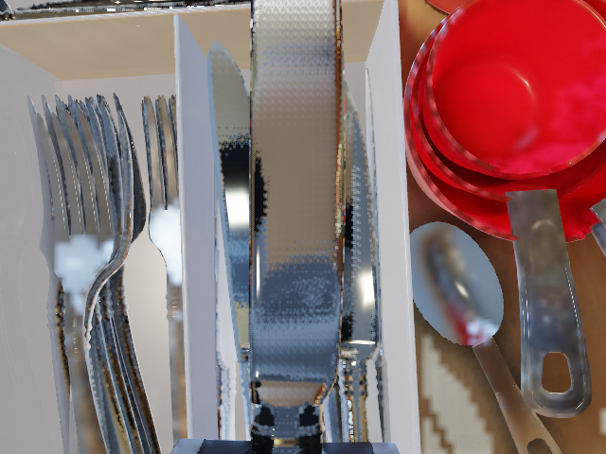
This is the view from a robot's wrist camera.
Which sits closer to the camera, the metal spoon near (448, 284) or point (595, 227), in this frame? Point (595, 227) is closer.
Ranking point (315, 82) and point (354, 404) by distance from the camera, which comes out farther? I'd go with point (354, 404).
Is point (516, 448) set back farther from the camera than point (252, 77)? Yes
Say the depth of the dinner fork near (115, 265). A rough figure will do. Its depth is about 15 cm.
At what distance from the camera does point (544, 131) appear? A rough figure will do. I'd estimate 15 cm.
distance from camera to point (111, 169)? A rough figure will do. Approximately 15 cm.
Not the pixel distance, the real one: how far is the dinner fork near (115, 265) from point (516, 448)? A rough figure will do. roughly 18 cm
